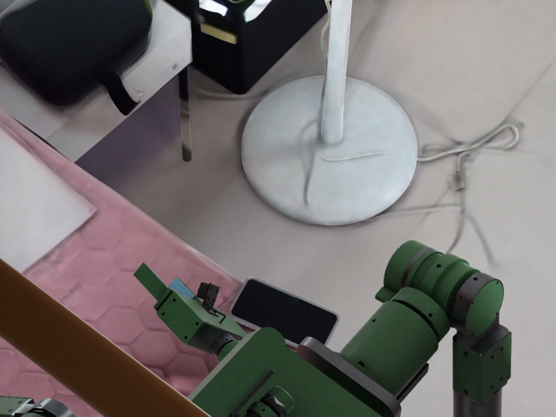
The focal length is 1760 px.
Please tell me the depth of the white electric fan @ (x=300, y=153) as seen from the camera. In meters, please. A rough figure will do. 3.7
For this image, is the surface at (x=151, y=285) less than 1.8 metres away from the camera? nope
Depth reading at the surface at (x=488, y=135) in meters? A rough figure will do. 3.7
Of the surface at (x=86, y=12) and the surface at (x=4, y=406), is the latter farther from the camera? nope
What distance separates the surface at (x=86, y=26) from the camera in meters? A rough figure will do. 3.2
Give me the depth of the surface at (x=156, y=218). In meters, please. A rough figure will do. 3.6
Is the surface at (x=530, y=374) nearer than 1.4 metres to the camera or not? nope
